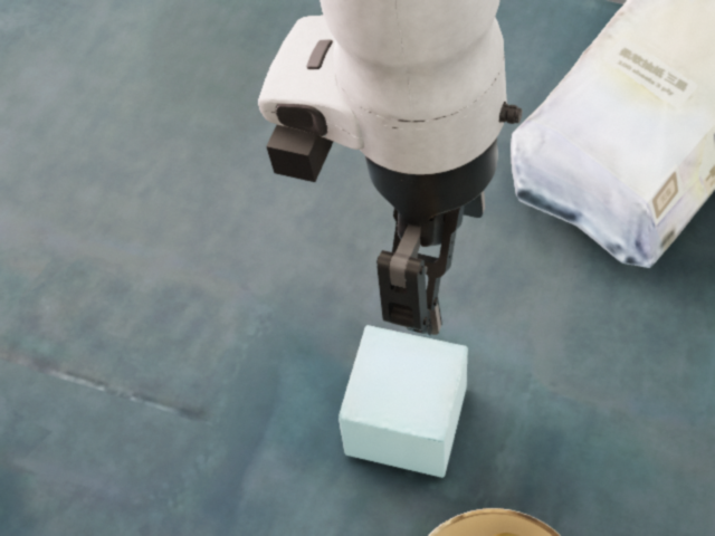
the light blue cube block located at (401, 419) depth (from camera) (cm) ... 88.7
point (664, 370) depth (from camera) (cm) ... 96.6
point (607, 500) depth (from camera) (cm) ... 92.2
